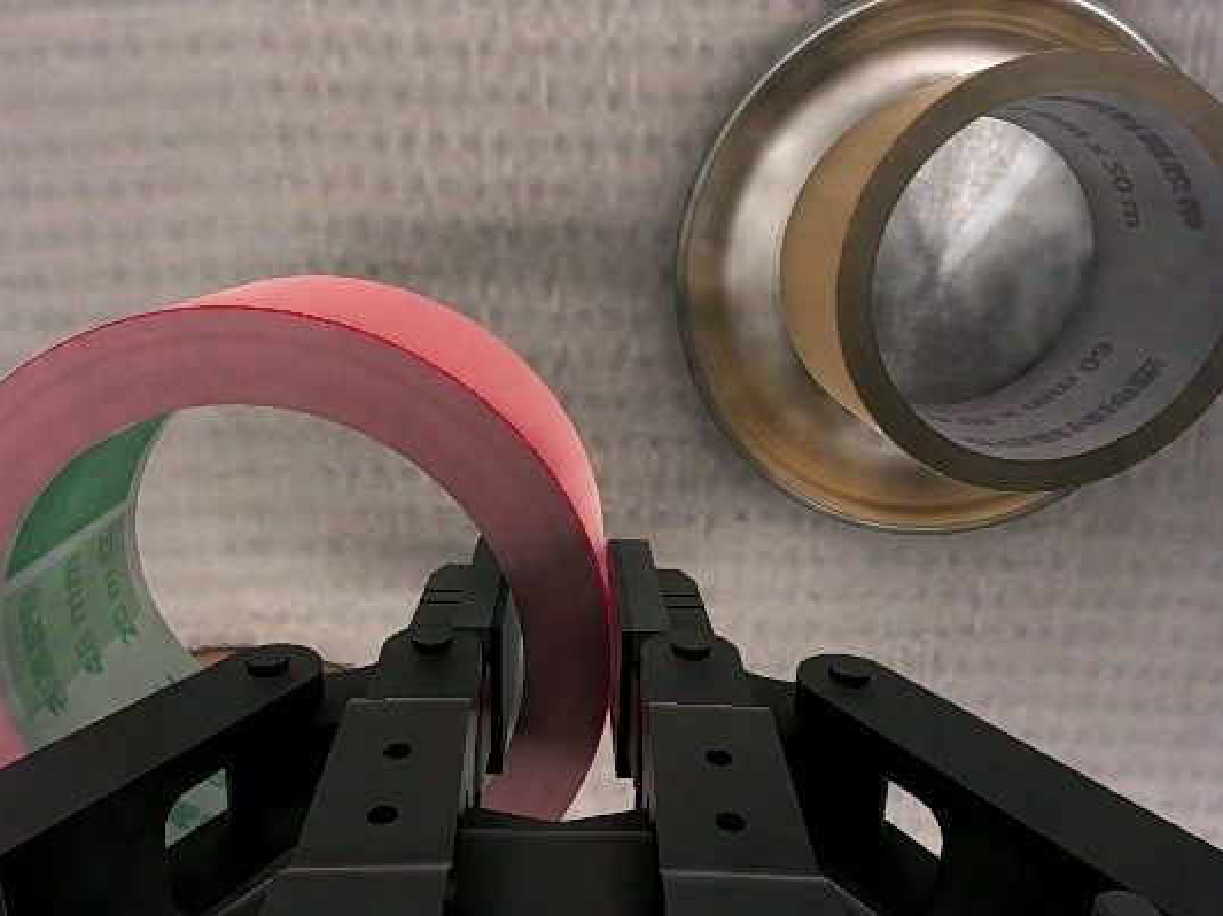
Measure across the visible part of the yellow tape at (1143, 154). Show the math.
Physical size ≈ 9.1 cm
Opposite edges: (967, 73), (1102, 479)
Apparent size = √((1102 − 967)² + (479 − 73)²) = 428 px
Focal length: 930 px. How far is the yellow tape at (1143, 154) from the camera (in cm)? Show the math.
Distance = focal length × physical size / apparent size = 930 × 9.1 / 428 = 19.8 cm
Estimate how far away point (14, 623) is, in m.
0.138
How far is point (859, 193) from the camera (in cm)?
18.9
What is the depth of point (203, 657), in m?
0.275
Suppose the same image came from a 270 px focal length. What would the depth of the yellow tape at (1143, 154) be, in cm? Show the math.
Distance = focal length × physical size / apparent size = 270 × 9.1 / 428 = 5.7 cm
